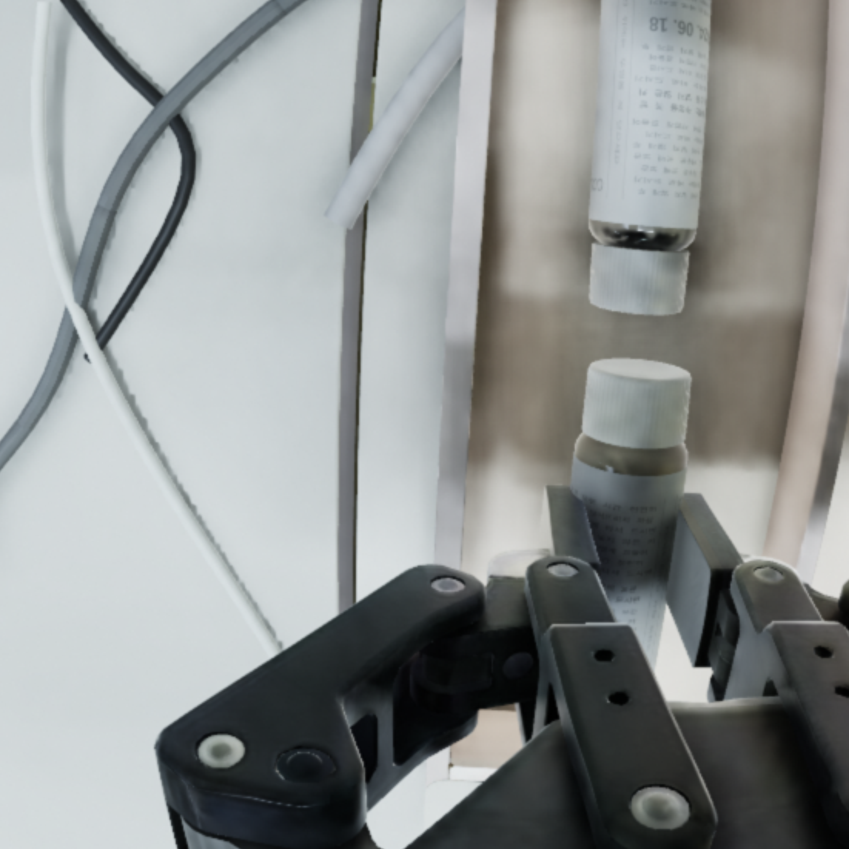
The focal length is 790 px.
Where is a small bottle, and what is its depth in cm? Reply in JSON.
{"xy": [635, 53], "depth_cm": 15.0}
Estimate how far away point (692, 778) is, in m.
0.070
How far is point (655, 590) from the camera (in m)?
0.157
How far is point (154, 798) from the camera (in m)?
0.233
